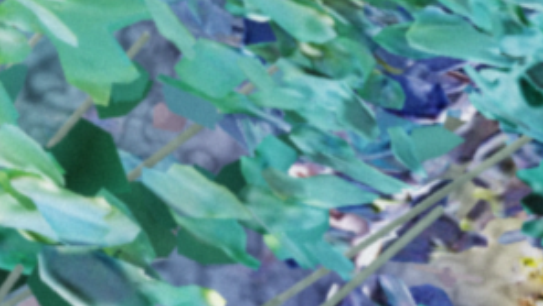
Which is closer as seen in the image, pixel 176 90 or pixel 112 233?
pixel 112 233

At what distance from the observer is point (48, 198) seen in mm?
516

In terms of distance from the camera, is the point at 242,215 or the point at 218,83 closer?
the point at 242,215

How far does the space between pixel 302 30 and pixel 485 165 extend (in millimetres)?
120

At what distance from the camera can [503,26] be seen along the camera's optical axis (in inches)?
22.49

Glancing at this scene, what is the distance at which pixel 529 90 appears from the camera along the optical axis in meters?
0.568

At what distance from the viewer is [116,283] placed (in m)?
0.508

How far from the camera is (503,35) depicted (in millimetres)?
547

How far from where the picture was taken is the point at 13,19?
0.551 metres

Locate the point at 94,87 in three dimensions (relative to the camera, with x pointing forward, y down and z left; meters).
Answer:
(0.542, -0.013, 0.034)

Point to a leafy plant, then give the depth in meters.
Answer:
(520,94), 0.566 meters

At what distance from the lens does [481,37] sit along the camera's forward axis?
1.868ft

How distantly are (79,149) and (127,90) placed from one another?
0.93 inches

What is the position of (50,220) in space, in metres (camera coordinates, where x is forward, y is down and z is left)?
(0.509, 0.012, 0.040)

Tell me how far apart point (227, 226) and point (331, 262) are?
0.077 ft

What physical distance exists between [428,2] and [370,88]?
0.042m

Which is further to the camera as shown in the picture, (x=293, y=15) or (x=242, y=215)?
(x=293, y=15)

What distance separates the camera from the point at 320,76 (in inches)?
22.36
